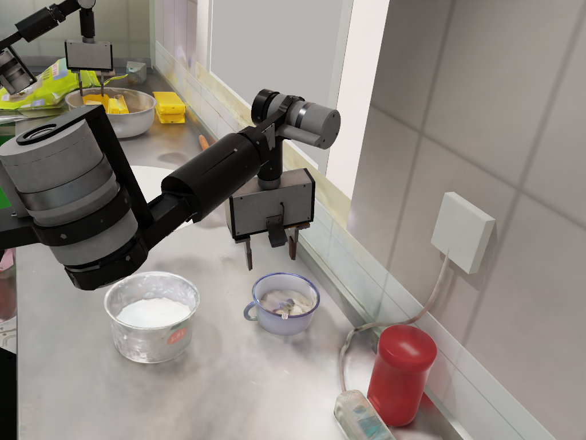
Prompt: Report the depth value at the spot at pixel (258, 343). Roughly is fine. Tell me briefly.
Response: It's 95cm away.

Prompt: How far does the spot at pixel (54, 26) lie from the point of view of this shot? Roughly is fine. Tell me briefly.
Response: That's 162cm.

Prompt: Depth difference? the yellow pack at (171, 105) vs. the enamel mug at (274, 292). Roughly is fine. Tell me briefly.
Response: Close to 85cm.

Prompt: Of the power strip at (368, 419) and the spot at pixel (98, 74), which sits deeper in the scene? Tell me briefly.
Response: That's the spot at pixel (98, 74).

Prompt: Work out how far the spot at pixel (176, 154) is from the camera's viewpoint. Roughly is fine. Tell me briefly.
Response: 167cm or so.

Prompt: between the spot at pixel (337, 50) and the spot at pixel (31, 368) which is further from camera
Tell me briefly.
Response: The spot at pixel (337, 50) is the more distant one.

